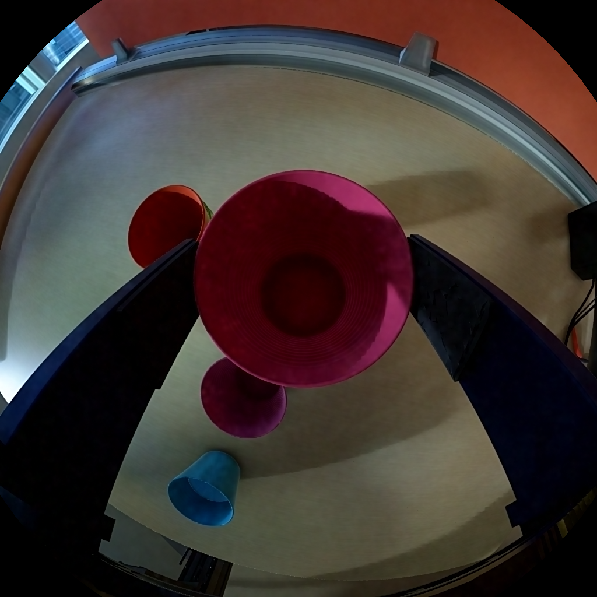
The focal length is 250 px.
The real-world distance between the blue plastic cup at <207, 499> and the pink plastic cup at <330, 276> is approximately 30.4 centimeters.
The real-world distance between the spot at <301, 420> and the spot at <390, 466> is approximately 14.5 centimeters.
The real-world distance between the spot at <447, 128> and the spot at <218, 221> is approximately 46.0 centimeters.
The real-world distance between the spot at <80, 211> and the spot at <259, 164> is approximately 34.8 centimeters.
